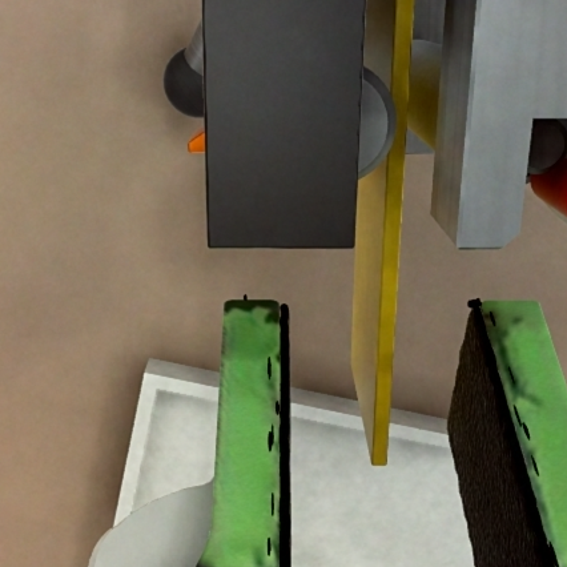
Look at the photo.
pixel (201, 445) to pixel (418, 36) straight line (inches): 7.7
distance camera to pixel (201, 445) (inches): 11.2
pixel (87, 57) depth estimate (inches): 9.5
